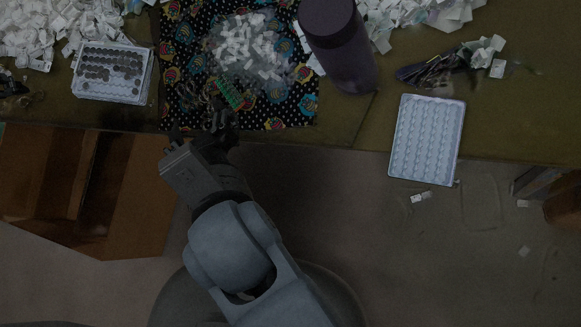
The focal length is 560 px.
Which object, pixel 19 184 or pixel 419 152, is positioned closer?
pixel 419 152

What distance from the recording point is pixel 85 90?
3.105ft

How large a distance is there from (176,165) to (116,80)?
421mm

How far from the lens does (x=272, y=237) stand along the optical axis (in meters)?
0.566

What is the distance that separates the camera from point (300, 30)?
2.873 feet

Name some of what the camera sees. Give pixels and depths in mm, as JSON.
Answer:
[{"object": "empty white tray", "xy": [426, 144], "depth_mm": 818}]

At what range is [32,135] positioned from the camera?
5.123ft

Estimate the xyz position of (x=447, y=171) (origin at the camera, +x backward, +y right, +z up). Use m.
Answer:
(-0.803, 0.227, -0.012)

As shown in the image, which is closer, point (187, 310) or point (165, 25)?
point (165, 25)

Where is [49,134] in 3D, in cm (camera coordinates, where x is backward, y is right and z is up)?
(-161.6, -70.1, 8.5)

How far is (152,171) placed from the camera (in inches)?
58.67

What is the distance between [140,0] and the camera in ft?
3.185

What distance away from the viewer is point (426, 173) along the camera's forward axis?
81.0 cm

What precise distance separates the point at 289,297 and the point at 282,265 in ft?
0.110

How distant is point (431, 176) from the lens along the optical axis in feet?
2.655

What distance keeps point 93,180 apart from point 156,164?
0.564ft

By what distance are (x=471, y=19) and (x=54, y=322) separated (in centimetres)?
69.4

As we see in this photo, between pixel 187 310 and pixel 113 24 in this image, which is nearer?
pixel 113 24
